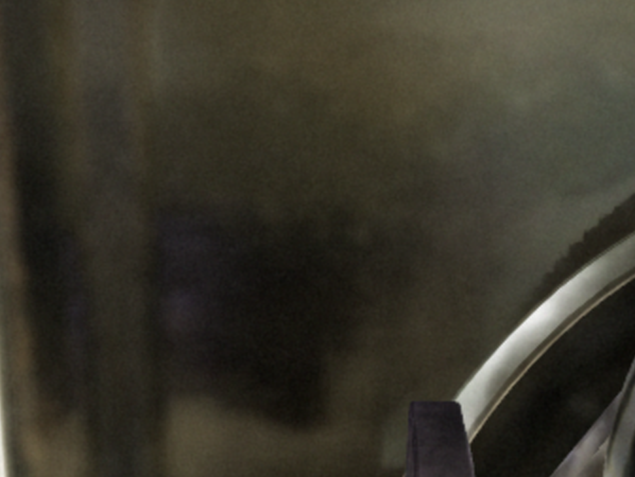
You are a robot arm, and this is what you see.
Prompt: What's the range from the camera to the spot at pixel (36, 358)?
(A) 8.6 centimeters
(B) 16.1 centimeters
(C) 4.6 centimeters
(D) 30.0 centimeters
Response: (B) 16.1 centimeters

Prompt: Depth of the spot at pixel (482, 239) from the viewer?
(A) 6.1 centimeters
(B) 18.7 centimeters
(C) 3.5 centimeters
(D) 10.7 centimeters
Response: (B) 18.7 centimeters

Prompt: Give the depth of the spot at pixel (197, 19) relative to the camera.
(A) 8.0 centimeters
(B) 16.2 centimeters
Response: (B) 16.2 centimeters

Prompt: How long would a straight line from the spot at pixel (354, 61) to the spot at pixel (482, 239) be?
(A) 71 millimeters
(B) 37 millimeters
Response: (B) 37 millimeters

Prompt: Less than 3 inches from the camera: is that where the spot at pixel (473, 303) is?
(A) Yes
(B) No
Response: (B) No

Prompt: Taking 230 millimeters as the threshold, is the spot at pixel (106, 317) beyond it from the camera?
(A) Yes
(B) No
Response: (B) No

